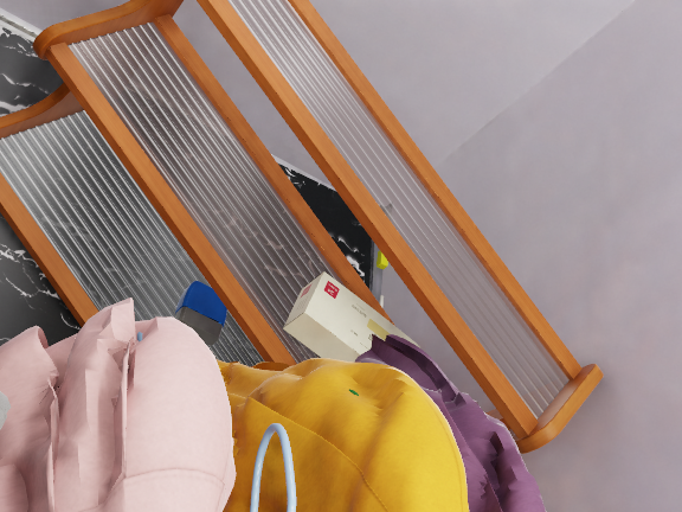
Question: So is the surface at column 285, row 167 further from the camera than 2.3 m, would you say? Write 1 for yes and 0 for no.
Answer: 0

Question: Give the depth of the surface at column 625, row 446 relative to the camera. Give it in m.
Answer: Around 0.675 m

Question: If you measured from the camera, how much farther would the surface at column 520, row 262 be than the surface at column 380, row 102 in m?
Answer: Around 0.145 m

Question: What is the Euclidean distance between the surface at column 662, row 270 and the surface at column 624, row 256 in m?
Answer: Around 0.047 m

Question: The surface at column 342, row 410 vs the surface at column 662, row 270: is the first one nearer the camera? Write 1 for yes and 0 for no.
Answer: 1

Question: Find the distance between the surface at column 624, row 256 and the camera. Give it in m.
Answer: Around 0.756 m

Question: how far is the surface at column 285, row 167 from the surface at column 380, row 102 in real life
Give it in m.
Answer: Around 0.345 m

